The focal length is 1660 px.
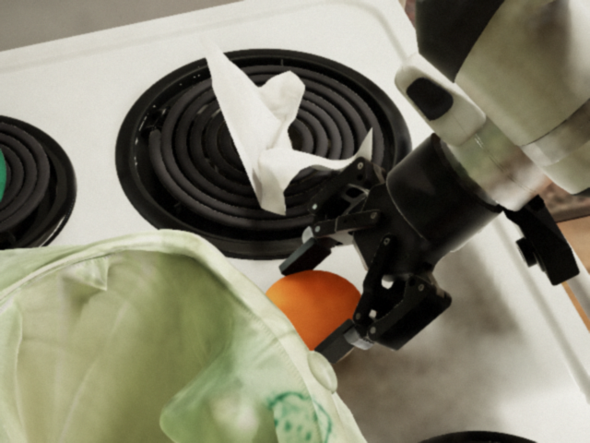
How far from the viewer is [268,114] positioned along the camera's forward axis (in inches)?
53.93

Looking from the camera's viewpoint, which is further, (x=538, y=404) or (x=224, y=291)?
(x=538, y=404)

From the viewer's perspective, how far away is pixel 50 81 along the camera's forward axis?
1.441m

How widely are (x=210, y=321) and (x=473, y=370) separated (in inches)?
10.90

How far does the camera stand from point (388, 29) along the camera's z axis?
1.484 meters

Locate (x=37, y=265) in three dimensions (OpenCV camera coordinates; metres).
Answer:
(-0.156, 0.026, 1.000)

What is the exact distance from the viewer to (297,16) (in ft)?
4.925

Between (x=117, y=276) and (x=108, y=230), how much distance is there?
11.61 inches

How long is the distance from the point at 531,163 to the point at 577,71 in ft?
0.426

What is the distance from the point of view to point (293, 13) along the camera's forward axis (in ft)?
4.932

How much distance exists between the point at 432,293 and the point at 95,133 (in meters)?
0.391

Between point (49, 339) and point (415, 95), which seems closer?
point (49, 339)

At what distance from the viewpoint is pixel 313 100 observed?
4.624 feet

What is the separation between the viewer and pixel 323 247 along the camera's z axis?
1233mm

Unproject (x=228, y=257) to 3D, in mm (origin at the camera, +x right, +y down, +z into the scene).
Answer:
(-53, 28, 1303)

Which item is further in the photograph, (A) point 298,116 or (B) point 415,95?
(A) point 298,116

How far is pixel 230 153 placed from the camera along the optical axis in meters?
1.364
